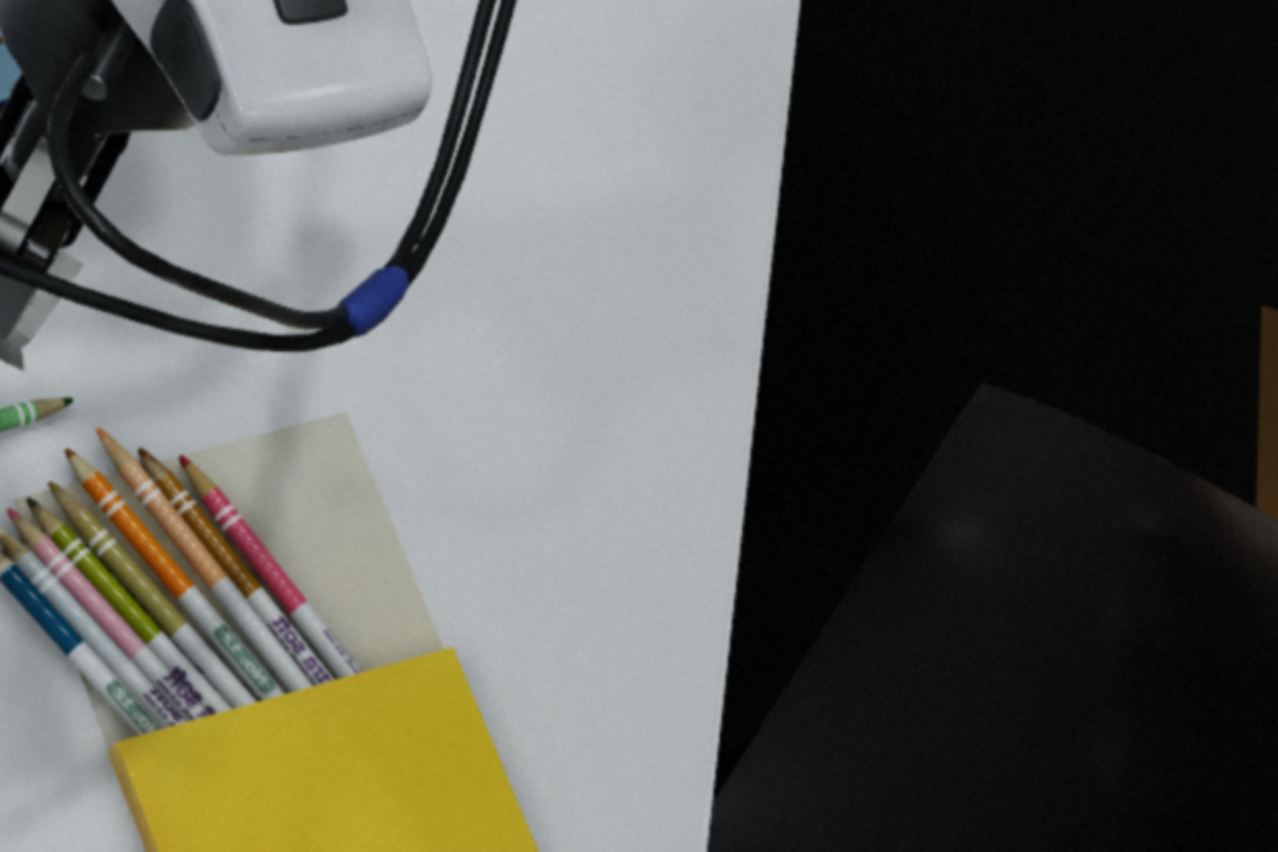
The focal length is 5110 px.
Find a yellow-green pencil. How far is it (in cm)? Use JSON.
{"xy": [96, 571], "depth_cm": 158.7}
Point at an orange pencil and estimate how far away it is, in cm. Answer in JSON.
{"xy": [251, 675], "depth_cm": 158.8}
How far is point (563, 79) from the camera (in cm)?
173.9
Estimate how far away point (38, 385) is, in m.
1.621
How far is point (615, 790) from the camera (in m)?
1.618
